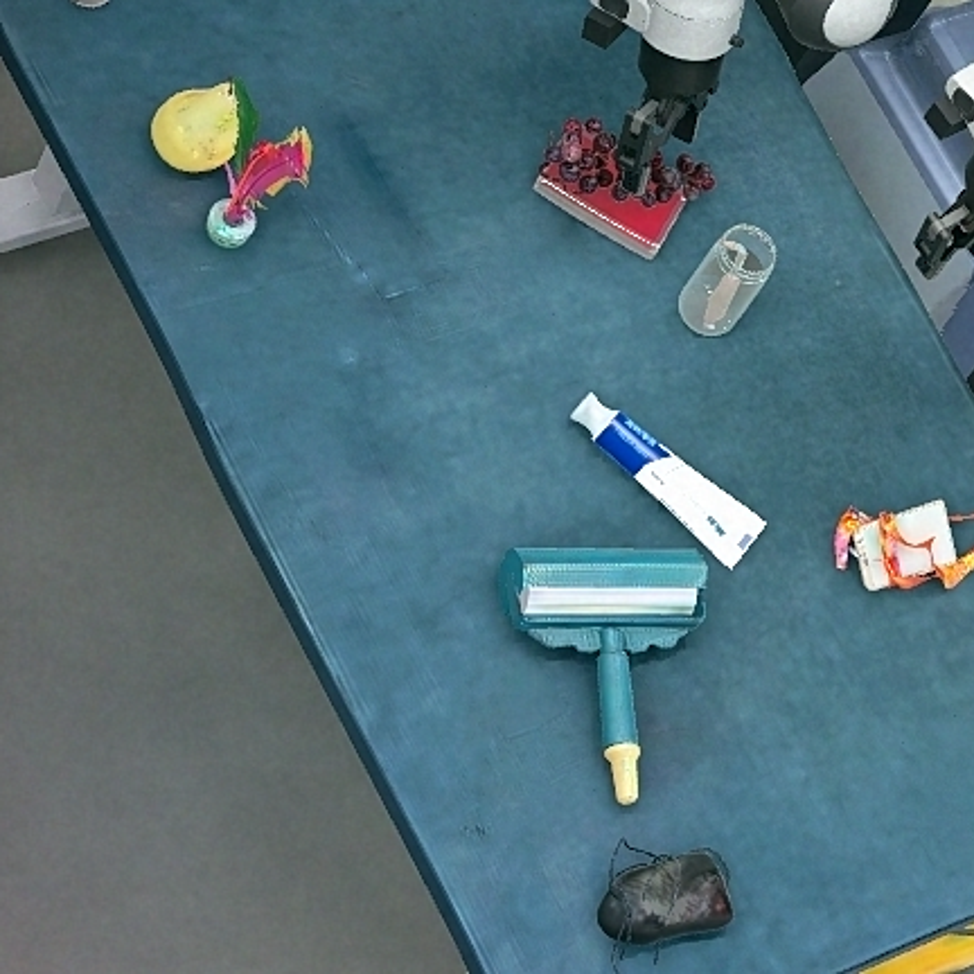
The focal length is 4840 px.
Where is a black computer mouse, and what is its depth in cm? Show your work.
Pixel: (673, 907)
Endpoints: (599, 905), (732, 905)
Size in pixels = 732 - 599 = 133 px
Real size ≈ 11.6 cm
Distance = focal length · real size / size in pixels = 4840 · 11.6 / 133 = 422.1 cm
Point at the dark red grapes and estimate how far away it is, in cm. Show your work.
Pixel: (598, 156)
Endpoints: (581, 193), (596, 117)
Size in pixels = √((596 - 581)² + (193 - 117)²) = 77 px
Real size ≈ 7.3 cm
Distance = focal length · real size / size in pixels = 4840 · 7.3 / 77 = 458.9 cm
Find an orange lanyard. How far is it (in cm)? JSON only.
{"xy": [889, 537], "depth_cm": 433.1}
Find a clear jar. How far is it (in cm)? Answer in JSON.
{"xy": [727, 291], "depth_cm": 432.5}
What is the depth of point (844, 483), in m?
4.377
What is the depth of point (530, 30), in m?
4.481
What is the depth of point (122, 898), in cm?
474.1
